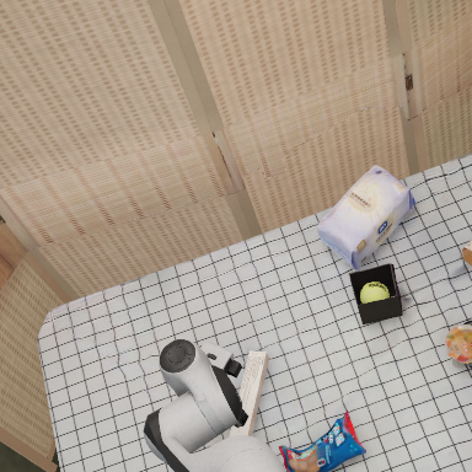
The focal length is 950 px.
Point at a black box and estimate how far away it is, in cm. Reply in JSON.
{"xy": [384, 271], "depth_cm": 220.0}
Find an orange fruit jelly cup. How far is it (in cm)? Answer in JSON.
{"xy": [456, 342], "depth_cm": 211.3}
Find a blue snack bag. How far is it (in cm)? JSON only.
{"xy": [316, 462], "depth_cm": 206.1}
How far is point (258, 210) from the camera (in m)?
2.728
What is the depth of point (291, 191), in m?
2.703
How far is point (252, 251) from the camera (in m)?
2.395
